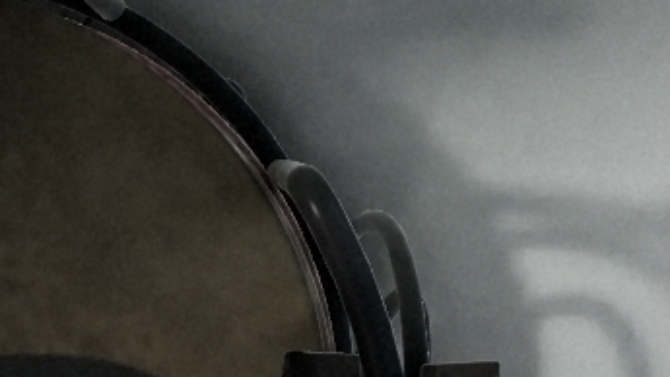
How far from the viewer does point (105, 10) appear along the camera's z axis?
0.213 m

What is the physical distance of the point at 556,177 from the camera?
0.758 feet

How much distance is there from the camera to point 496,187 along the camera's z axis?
23.2cm

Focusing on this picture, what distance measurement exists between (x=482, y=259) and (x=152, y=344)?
57mm

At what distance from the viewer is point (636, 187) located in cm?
23.0

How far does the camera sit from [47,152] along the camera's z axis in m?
0.192

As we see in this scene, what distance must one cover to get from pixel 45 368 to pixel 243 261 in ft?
0.083

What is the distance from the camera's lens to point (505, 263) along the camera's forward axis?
23.1 centimetres

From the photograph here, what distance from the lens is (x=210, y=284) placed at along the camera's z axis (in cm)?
19.2

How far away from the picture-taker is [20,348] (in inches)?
7.56

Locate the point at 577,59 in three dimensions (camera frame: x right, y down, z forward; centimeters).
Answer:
(3.3, -1.8, 23.2)

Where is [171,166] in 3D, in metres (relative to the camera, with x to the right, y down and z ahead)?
(-0.018, -0.002, 0.192)

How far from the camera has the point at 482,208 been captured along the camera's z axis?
0.760ft

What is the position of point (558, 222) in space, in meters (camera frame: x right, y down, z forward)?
(0.031, 0.005, 0.231)

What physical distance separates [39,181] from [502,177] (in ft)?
0.225
